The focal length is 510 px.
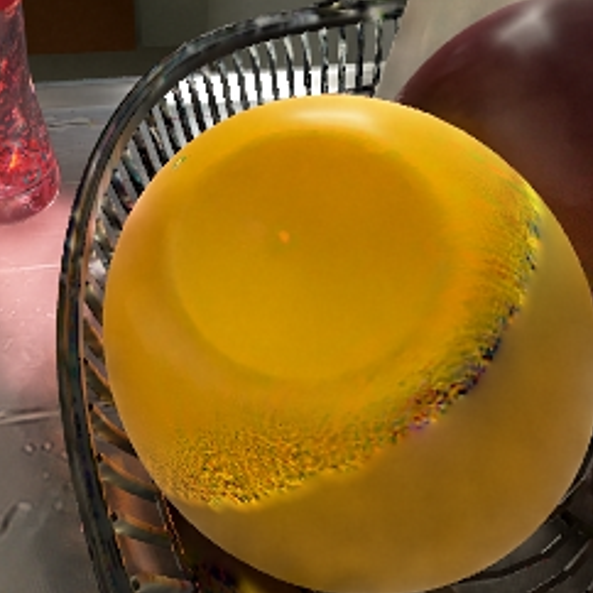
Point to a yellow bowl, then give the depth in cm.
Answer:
[425, 371], 10.6 cm

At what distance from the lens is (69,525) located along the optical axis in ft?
0.601

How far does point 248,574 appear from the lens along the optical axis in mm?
171

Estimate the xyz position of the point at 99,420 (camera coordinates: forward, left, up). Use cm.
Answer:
(15.5, 6.1, -3.6)

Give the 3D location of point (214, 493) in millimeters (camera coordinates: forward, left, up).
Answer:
(122, 20, -42)

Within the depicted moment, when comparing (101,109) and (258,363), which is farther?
(101,109)

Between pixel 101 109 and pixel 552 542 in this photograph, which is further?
pixel 101 109

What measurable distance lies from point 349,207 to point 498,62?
0.405 feet

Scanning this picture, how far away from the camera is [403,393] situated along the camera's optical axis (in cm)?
10.6

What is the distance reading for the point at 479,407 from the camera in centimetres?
11.1

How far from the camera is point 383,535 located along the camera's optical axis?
0.120 metres

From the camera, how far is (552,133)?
182 millimetres

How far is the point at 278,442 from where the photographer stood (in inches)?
4.25

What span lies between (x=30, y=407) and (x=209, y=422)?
0.131m

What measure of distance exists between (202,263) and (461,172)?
2.35 inches

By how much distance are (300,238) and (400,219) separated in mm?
21

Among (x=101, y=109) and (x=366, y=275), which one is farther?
(x=101, y=109)

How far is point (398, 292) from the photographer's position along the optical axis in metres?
0.108
